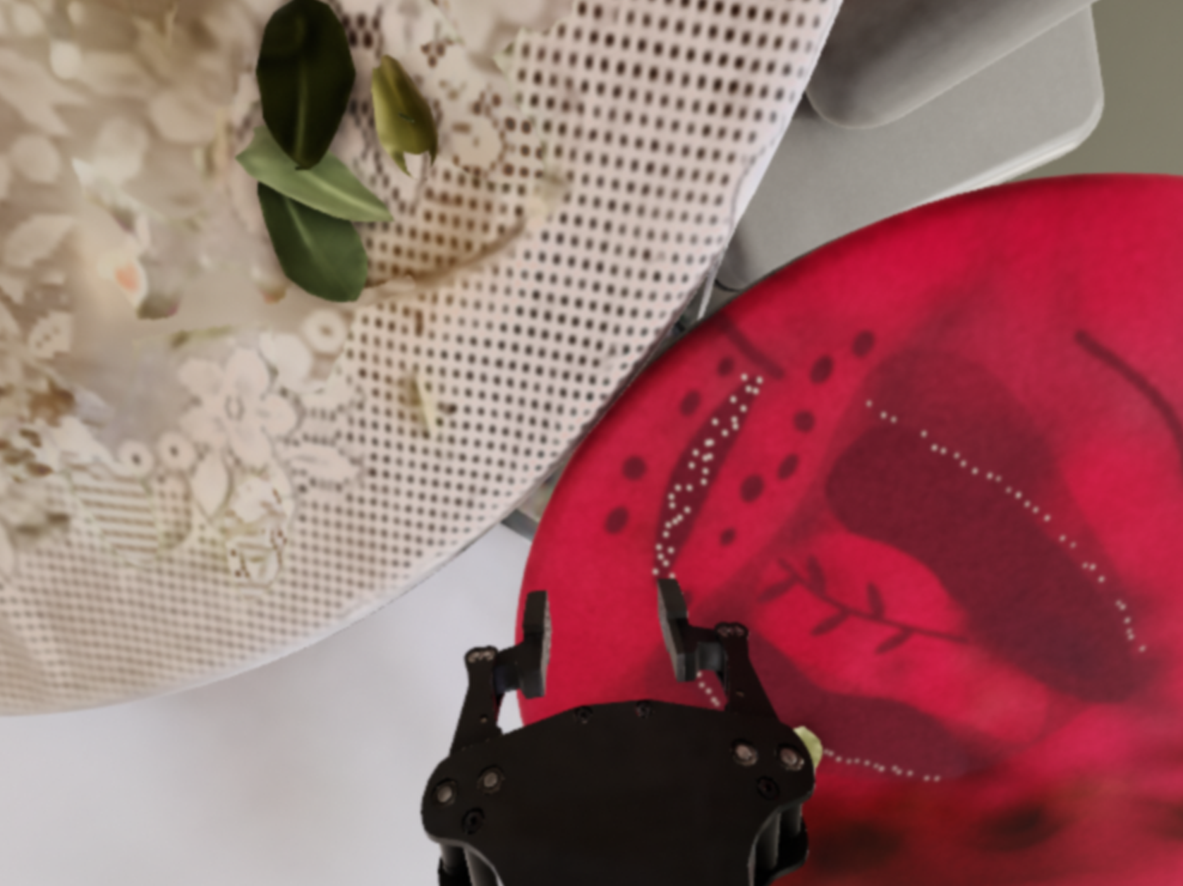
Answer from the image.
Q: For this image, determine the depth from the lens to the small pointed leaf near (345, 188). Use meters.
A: Around 0.19 m.
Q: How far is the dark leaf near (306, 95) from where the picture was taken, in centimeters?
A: Around 17 cm.
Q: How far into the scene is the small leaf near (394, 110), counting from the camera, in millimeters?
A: Around 180 mm.
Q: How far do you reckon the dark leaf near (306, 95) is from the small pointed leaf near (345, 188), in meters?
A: Around 0.03 m.
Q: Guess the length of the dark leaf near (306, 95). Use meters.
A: Around 0.06 m.
